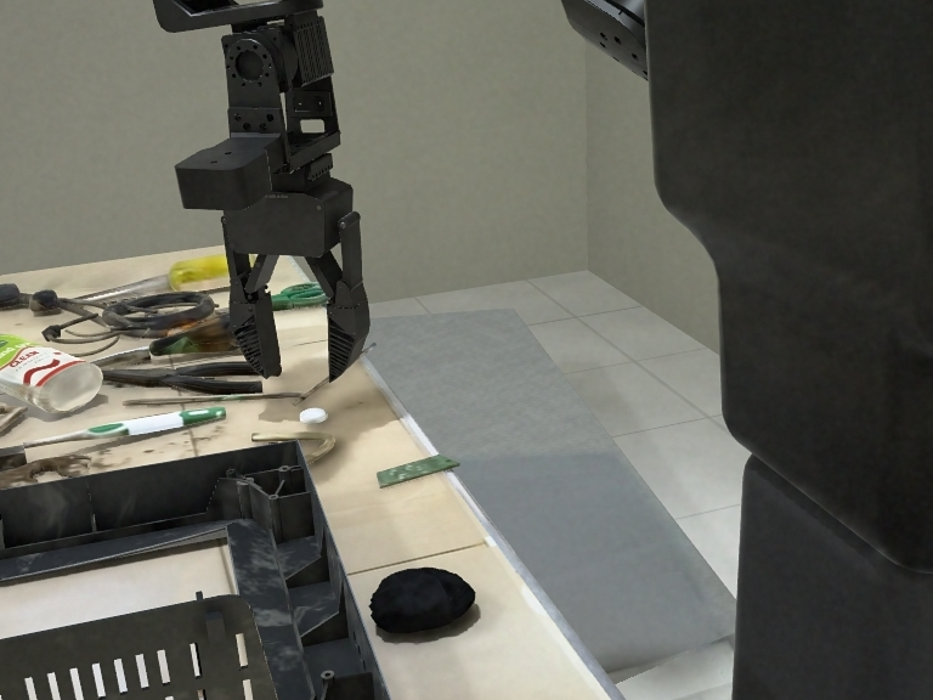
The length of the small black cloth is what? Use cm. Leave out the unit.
5.9

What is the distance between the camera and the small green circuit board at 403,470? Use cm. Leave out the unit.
79.2

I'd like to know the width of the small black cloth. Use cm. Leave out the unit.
3.6

